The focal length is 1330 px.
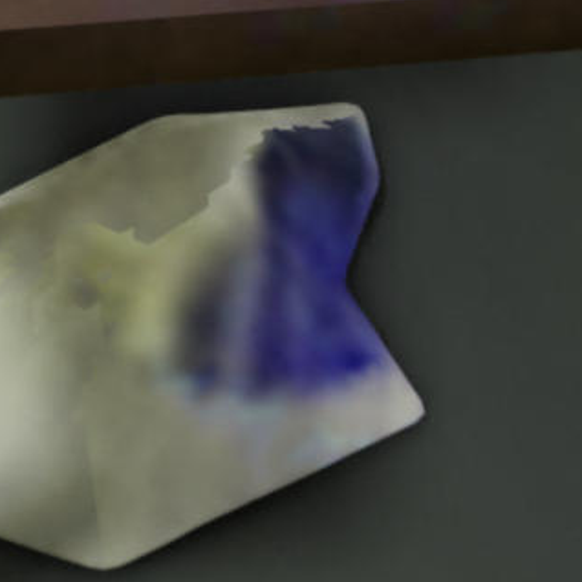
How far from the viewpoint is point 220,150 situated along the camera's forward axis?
352 millimetres

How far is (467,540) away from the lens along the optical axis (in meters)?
0.338

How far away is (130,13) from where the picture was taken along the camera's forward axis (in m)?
0.424

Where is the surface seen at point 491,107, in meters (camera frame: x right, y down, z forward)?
(0.060, -0.054, 0.408)

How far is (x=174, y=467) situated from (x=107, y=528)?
0.074 feet

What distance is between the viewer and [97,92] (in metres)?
0.405

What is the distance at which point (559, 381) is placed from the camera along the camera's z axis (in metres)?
0.362

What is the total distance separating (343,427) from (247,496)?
3.2 centimetres

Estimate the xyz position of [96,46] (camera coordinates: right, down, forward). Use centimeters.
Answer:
(-6.6, -8.2, 46.7)

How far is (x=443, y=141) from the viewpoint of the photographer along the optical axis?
40.1 cm

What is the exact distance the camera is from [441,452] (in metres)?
0.350

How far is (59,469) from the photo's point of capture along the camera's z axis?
32.5 cm

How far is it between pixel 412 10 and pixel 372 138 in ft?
0.297
